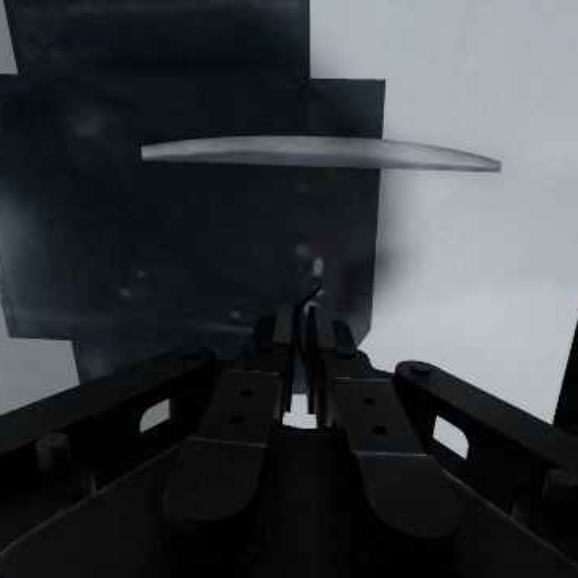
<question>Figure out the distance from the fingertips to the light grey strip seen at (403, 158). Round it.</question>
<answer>It measures 7 centimeters.</answer>
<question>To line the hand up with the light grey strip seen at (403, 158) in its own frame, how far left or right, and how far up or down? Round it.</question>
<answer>Go 4 centimeters right and 6 centimeters up.</answer>
